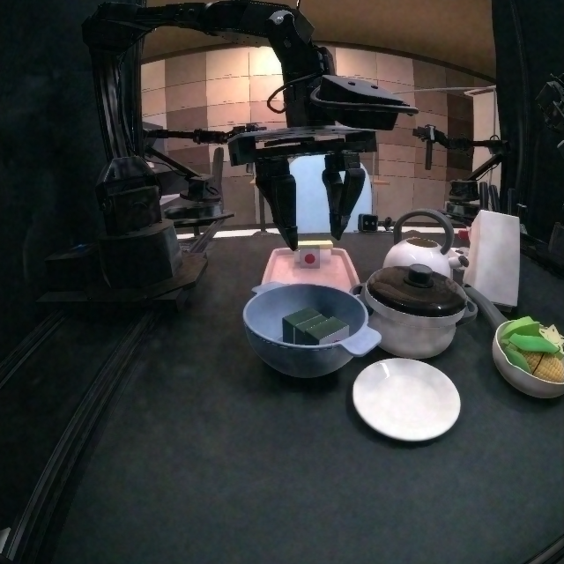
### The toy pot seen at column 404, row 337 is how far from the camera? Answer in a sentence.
The distance from the camera to the toy pot seen at column 404, row 337 is 253 mm.

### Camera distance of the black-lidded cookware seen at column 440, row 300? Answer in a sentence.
The camera's distance to the black-lidded cookware seen at column 440, row 300 comes out to 239 mm.

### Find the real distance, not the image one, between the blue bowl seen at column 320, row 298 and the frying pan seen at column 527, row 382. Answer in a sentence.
Measured in 3D, the distance from the blue bowl seen at column 320, row 298 to the frying pan seen at column 527, row 382 is 242 mm.

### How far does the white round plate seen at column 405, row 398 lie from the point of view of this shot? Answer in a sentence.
The camera's distance to the white round plate seen at column 405, row 398 comes out to 217 mm.

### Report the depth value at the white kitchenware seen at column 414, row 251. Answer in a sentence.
The white kitchenware seen at column 414, row 251 is at a depth of 383 mm.

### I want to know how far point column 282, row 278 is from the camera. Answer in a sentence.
Seen from the camera, point column 282, row 278 lies at a depth of 460 mm.

